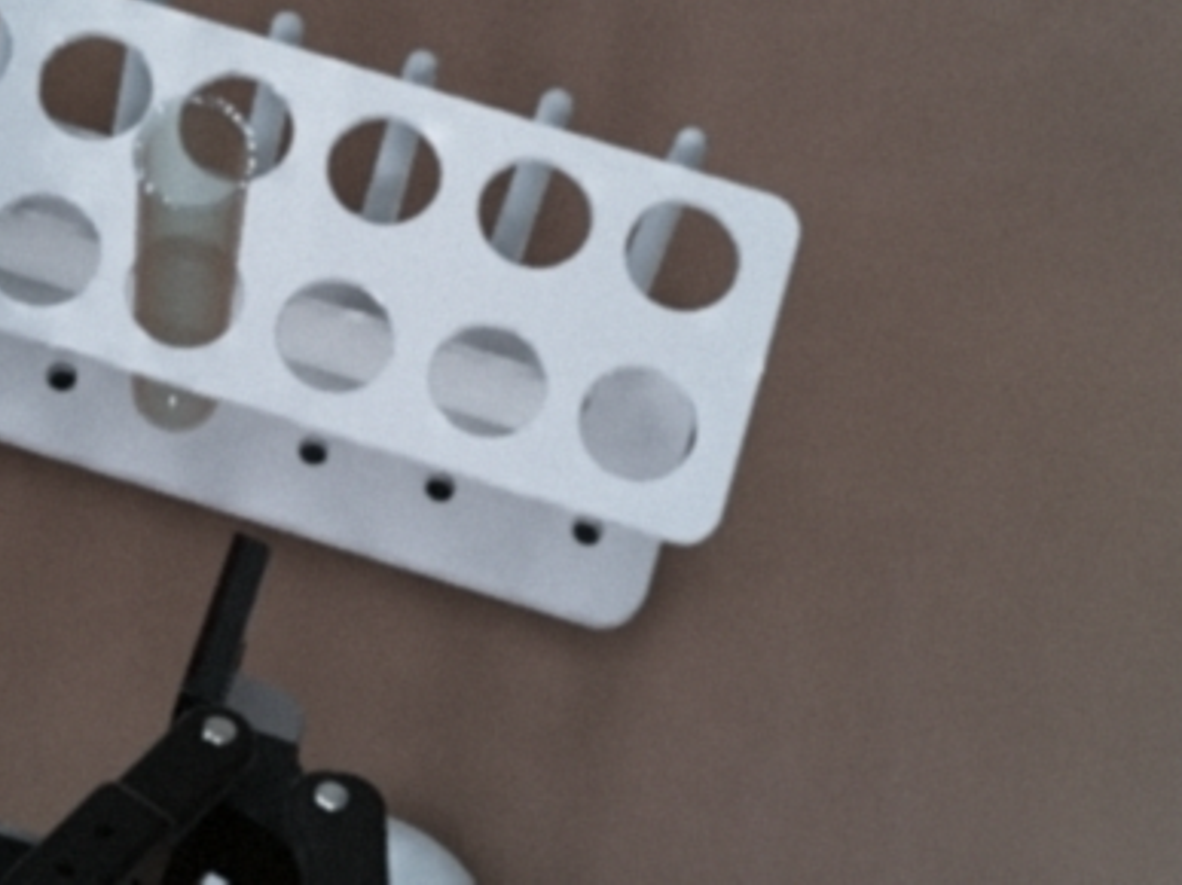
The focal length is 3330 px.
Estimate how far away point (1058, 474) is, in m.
0.71
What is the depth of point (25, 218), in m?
0.66
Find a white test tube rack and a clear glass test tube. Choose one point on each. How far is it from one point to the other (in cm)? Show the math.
White test tube rack: pixel (423, 453), depth ≈ 60.6 cm
Clear glass test tube: pixel (184, 242), depth ≈ 55.2 cm
Offset in the image plane ≈ 5.6 cm
Depth offset = 60.6 - 55.2 = 5.4 cm
Total distance = sqrt(offset in the image plane^2 + depth offset^2) = sqrt(5.6^2 + 5.4^2) = 7.8 cm
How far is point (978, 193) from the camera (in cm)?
73.1
